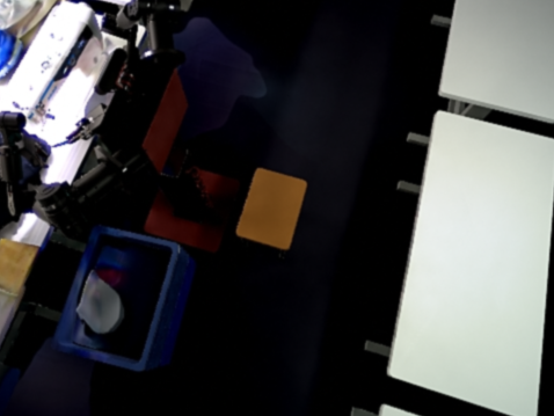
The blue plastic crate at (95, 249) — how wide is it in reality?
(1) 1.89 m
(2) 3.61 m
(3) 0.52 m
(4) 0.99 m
(3) 0.52 m
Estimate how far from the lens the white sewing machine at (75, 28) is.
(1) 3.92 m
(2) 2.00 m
(2) 2.00 m
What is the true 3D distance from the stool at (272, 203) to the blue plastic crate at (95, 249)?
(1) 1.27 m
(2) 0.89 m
(2) 0.89 m
